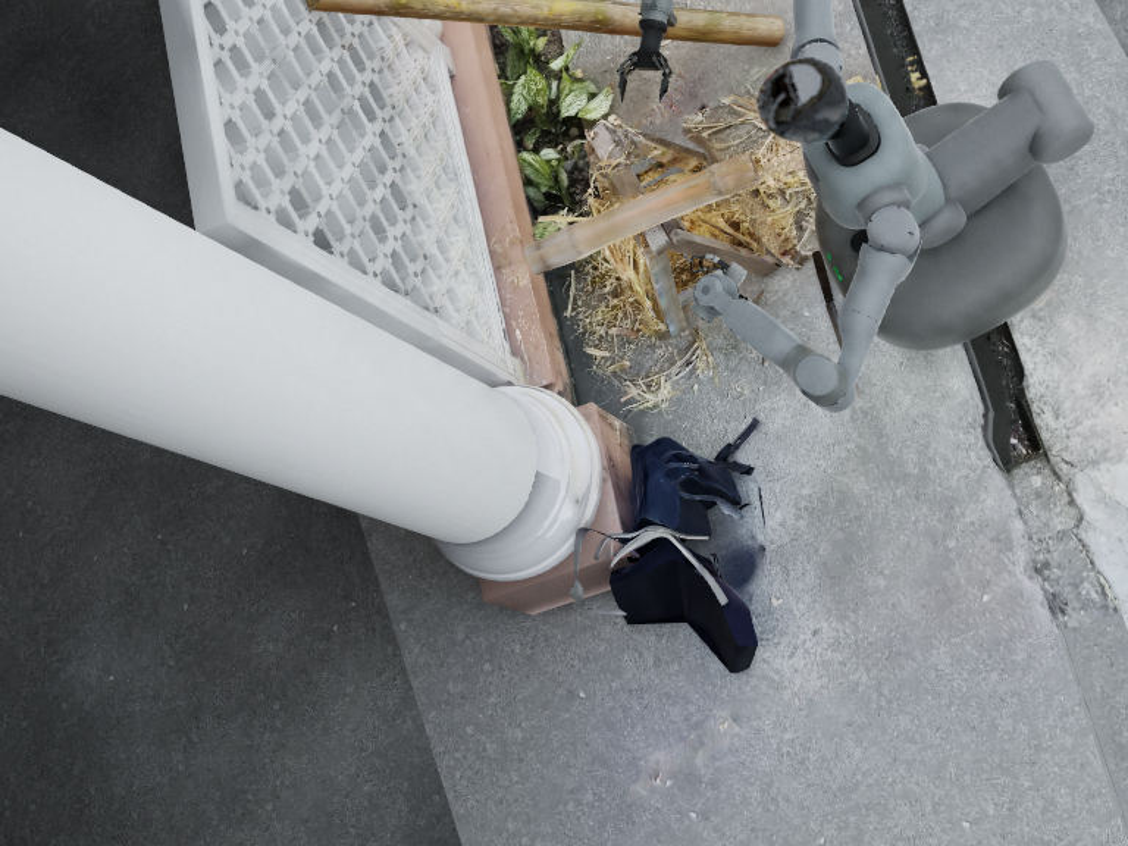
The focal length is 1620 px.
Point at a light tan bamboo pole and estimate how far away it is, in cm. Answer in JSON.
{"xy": [674, 201], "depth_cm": 385.4}
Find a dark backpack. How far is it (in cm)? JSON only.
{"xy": [658, 478], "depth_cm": 388.3}
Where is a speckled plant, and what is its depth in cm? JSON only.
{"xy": [535, 93], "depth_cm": 454.6}
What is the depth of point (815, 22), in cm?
355.6
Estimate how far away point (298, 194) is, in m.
3.37
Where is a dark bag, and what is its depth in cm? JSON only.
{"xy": [710, 599], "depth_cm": 394.1}
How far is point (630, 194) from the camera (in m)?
3.99
